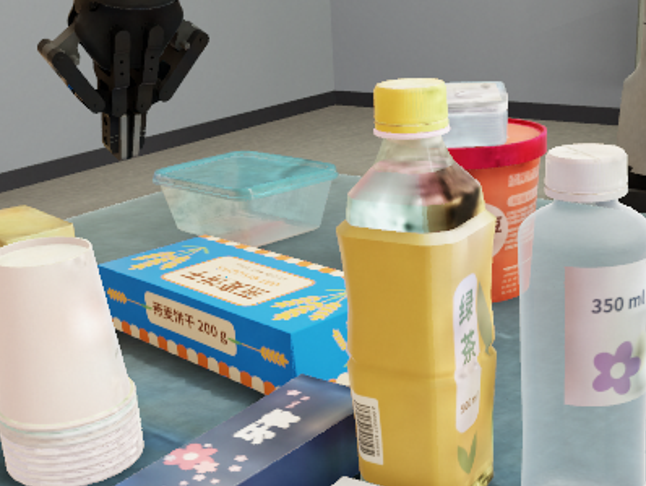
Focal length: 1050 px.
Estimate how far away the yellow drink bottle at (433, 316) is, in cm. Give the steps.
Real size ≈ 6.8 cm
Opposite edges: (347, 316), (493, 316)
Size in pixels = 493 - 347 = 146 px
Distance from the camera = focal length × real size / size in pixels = 1050 × 6.8 / 146 = 48.9 cm
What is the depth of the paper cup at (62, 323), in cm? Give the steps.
Real size ≈ 10.4 cm
Opposite edges: (58, 237), (67, 428)
Size in pixels = √((67 - 58)² + (428 - 237)²) = 191 px
Distance from the camera = focal length × real size / size in pixels = 1050 × 10.4 / 191 = 57.2 cm
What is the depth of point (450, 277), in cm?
45.0
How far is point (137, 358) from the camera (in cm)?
71.3
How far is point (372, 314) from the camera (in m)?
0.47
